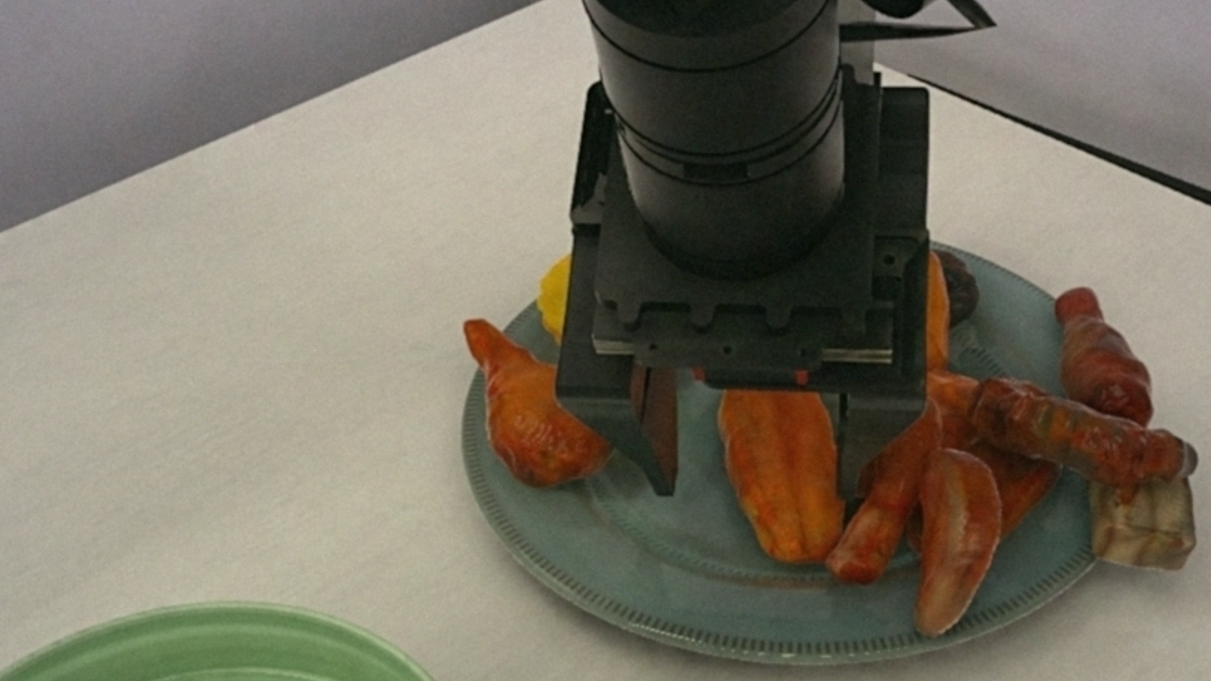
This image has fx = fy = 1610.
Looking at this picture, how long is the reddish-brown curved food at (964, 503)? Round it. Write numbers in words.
Five centimetres

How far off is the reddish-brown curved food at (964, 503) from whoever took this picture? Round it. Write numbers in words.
Forty-six centimetres

